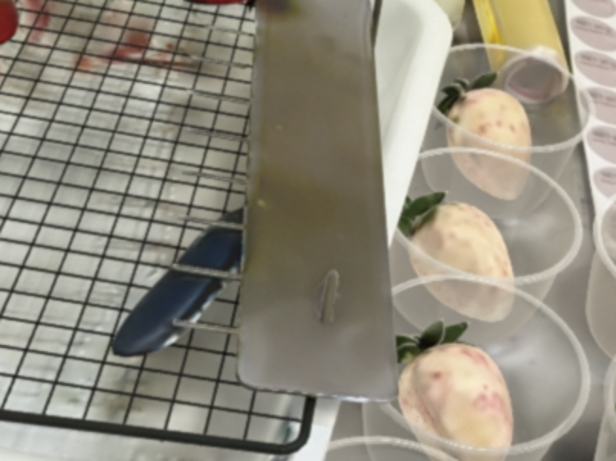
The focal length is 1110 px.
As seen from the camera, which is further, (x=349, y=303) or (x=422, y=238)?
(x=422, y=238)

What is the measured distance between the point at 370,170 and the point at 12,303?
0.569ft

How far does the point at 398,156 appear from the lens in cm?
53.3

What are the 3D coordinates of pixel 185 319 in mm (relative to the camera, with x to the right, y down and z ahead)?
(-45, 34, 422)

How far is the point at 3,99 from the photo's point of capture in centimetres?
63.0

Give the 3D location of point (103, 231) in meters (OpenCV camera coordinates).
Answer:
(-0.100, 0.001, 0.562)

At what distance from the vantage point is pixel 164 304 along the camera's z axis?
42.6cm

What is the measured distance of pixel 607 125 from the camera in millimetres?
684

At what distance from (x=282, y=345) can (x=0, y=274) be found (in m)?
0.18

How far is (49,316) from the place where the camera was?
0.52m

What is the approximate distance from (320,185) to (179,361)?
0.334 ft

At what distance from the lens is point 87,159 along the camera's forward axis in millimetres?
603

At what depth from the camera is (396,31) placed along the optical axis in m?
0.65

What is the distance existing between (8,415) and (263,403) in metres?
0.13

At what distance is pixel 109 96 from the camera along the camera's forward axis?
646mm
